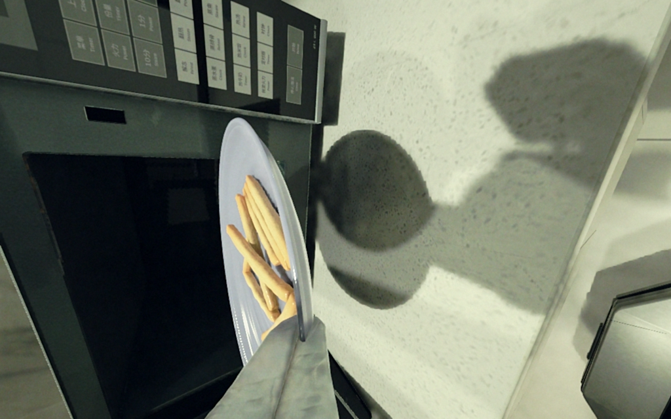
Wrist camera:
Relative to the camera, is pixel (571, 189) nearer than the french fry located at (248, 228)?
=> Yes.
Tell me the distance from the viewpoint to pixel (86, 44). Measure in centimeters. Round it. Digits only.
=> 14
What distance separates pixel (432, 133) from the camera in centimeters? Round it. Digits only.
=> 17
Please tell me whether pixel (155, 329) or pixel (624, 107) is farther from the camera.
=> pixel (155, 329)
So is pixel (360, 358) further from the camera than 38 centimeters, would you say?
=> No.
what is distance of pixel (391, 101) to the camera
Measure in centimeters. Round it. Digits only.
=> 20
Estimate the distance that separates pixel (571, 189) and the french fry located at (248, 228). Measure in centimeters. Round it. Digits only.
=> 19
